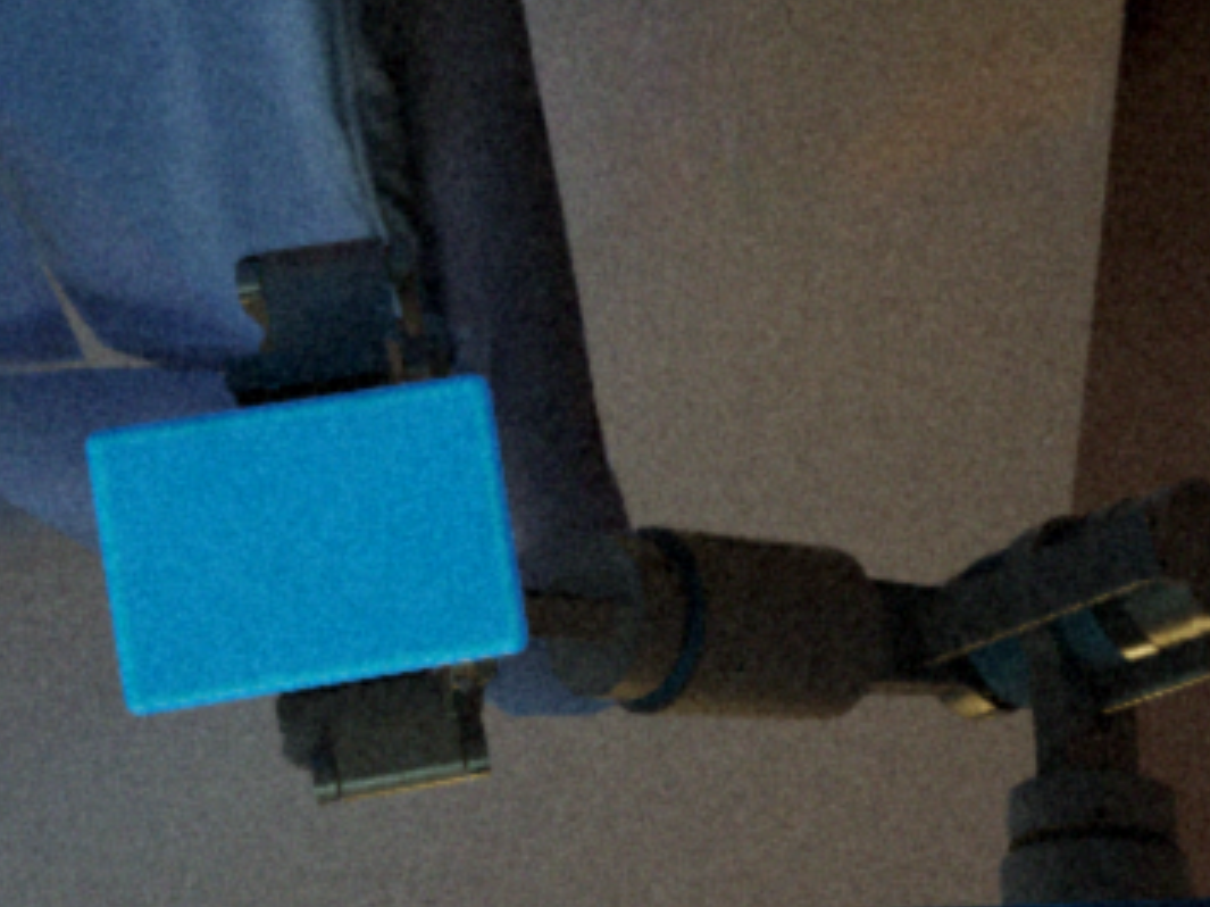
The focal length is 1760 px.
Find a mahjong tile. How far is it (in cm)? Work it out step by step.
Pixel: (417, 530)
Edges: (106, 574), (510, 512)
Size in pixels = √((510 - 106)² + (574 - 512)²) = 409 px
Actual size ≈ 5.0 cm
Distance from the camera = focal length × actual size / size in pixels = 1760 × 5.0 / 409 = 21.5 cm
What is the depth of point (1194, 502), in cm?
69.9
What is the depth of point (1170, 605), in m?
0.68
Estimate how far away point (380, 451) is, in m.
0.22
